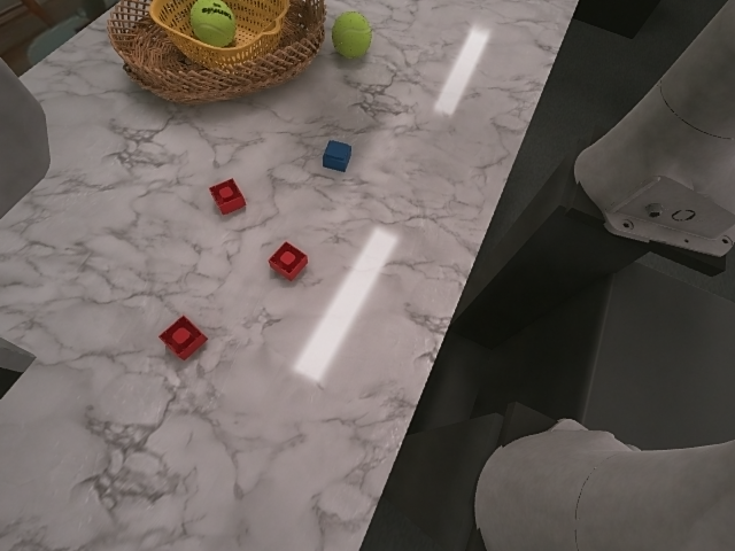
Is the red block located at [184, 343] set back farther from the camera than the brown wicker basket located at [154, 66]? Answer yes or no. no
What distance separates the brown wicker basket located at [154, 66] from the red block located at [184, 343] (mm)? ~431 millimetres
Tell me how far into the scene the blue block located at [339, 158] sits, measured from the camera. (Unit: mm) ~515 millimetres
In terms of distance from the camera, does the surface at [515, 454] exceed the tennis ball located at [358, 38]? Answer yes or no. no
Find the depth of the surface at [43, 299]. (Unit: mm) ~428 millimetres
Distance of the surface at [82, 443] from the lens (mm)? ~372 millimetres
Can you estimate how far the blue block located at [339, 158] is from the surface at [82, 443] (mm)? ~420 millimetres
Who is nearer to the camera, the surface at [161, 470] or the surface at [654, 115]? the surface at [161, 470]
